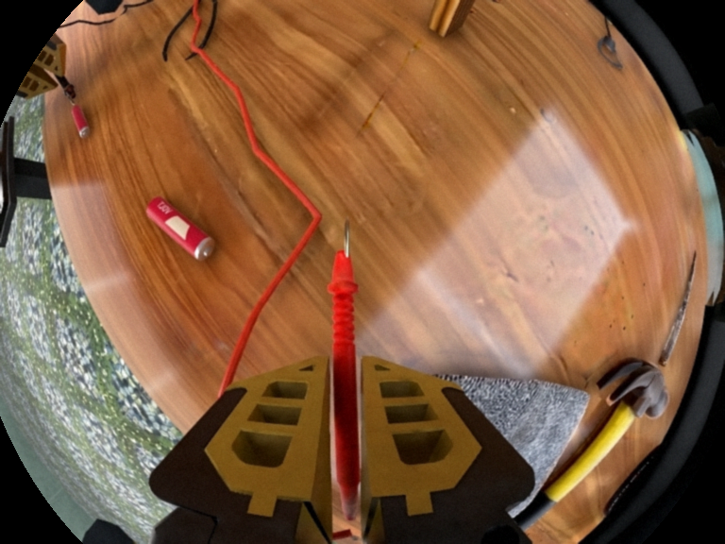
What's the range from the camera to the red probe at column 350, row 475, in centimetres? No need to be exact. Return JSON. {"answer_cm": 7}
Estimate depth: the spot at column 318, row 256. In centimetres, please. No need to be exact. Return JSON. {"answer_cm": 14}
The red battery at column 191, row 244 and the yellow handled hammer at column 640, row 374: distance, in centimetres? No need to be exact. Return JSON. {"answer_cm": 33}
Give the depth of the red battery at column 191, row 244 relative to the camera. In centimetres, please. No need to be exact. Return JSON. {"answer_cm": 12}
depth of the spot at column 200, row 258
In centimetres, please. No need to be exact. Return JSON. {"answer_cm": 12}
